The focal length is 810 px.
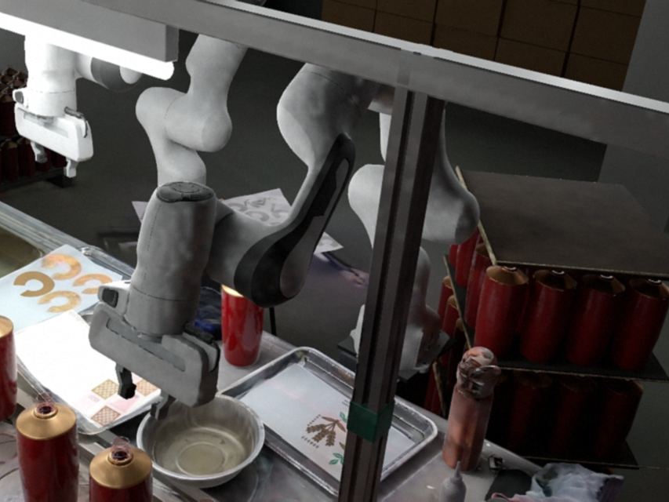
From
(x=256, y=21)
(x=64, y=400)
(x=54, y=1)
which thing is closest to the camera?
(x=256, y=21)

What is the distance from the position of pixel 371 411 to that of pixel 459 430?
1.227 feet

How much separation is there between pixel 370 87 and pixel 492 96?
377 mm

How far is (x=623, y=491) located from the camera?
2457mm

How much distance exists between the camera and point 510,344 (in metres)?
1.554

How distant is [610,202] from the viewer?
1.765 metres

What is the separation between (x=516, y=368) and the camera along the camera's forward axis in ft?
5.079

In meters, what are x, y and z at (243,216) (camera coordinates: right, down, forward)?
(-0.117, -0.045, 1.037)

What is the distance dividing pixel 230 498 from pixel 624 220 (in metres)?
0.977

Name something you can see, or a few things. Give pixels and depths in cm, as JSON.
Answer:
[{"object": "red bottle", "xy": [51, 434], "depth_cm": 106.6}, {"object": "steel tray", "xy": [304, 358], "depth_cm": 159.7}, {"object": "water bottle", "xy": [470, 411], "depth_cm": 129.7}]

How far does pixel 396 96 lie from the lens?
83.6 centimetres

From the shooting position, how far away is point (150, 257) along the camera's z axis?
956mm

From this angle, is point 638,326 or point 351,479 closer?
point 351,479

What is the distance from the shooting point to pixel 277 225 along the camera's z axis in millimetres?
1011

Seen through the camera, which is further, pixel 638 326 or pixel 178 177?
pixel 178 177

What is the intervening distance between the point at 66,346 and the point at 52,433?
17.36 inches

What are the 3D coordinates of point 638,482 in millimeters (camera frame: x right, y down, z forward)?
(928, 707, 2500)

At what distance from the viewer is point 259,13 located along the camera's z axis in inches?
35.66
